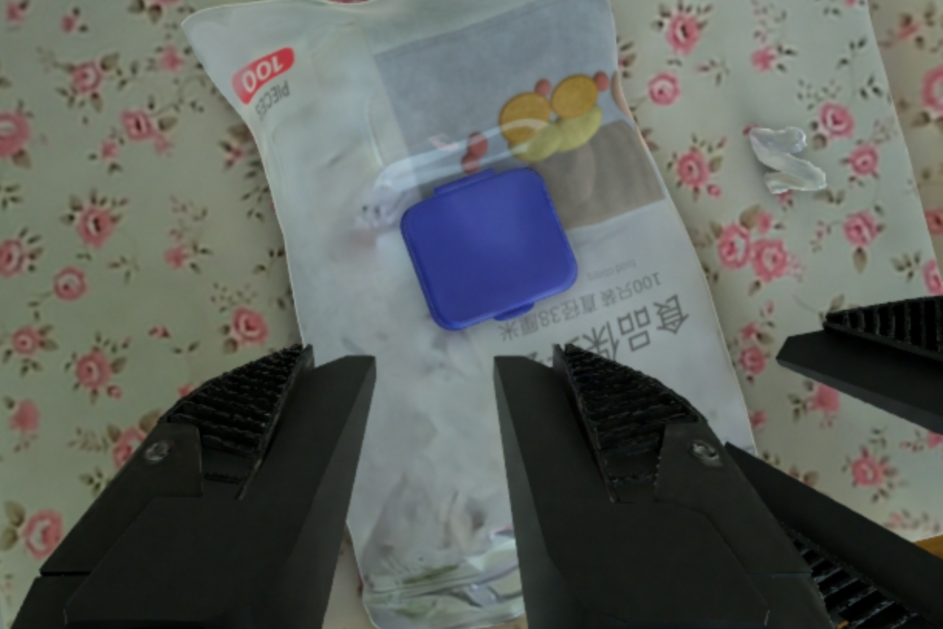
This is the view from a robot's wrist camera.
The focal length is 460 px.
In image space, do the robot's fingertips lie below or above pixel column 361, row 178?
In the frame, the robot's fingertips are below pixel column 361, row 178.

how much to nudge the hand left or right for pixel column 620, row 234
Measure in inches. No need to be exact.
About 4 inches right, I think.

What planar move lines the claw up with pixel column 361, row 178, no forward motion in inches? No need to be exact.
Needs 1 inch left and 2 inches up to point at pixel column 361, row 178.

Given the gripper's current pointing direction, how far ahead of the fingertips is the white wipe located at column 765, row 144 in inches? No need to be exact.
The white wipe located at column 765, row 144: 5 inches.

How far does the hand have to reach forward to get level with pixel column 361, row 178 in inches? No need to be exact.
Close to 3 inches.

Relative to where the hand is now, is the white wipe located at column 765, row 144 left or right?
Right, as far as I can tell.

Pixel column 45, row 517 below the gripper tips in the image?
Yes.

